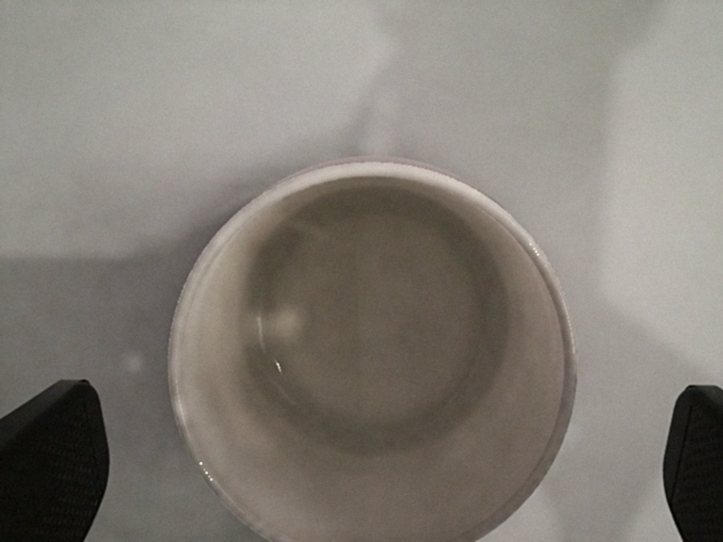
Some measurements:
**Question:** is the camera less than 40 cm away from point (x=696, y=374)
Yes or no?
**Answer:** Yes.

**Question:** Tell me if point (x=300, y=419) is nearer to the camera than 50 cm. Yes or no?
**Answer:** Yes.

**Question:** Estimate how far from the lens point (x=507, y=85) is. Answer in centimeters.
**Answer:** 21.7 cm.

**Question:** Please report the distance between the lens and point (x=76, y=496). Answer in centimeters.
**Answer:** 11.5 cm.

**Question:** Where along the depth axis is point (x=186, y=365), counting from the camera in centimeters?
**Answer:** 14.1 cm.

**Question:** Find the depth of point (x=301, y=199). Answer in centimeters.
**Answer:** 20.0 cm.

**Question:** Need depth of point (x=221, y=65) from the camera. Answer in centimeters.
**Answer:** 21.9 cm.

**Question:** Can you estimate how far point (x=696, y=374) is from point (x=186, y=365) in centimeters?
**Answer:** 16.3 cm.

